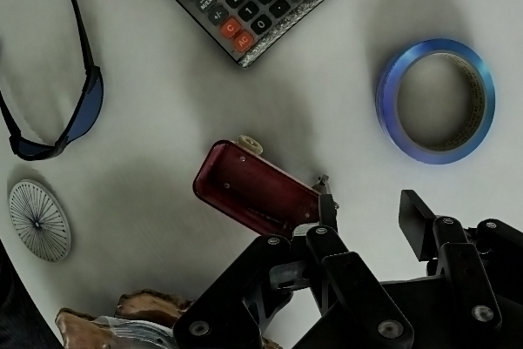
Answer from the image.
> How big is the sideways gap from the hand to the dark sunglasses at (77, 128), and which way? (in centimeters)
Estimate: 21.9 cm to the left.
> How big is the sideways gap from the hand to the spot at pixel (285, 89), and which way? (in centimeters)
Estimate: 4.7 cm to the left.
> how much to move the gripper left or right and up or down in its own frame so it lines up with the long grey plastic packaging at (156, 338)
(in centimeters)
It's 18.4 cm to the left and 17.5 cm down in the gripper's frame.
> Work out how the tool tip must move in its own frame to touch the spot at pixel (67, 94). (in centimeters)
Measured from the fingertips in the end effector's frame, the spot at pixel (67, 94) lies 25.7 cm to the left, 6.2 cm up and 9.6 cm forward.
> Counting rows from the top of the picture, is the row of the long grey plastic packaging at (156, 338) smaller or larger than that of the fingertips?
The row number is larger for the long grey plastic packaging at (156, 338).
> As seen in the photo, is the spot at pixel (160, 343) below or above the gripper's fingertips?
The spot at pixel (160, 343) appears below the gripper's fingertips in the photo.
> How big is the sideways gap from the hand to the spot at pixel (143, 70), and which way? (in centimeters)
Estimate: 16.8 cm to the left.
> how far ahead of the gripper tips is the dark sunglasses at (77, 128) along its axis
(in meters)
The dark sunglasses at (77, 128): 0.063 m.
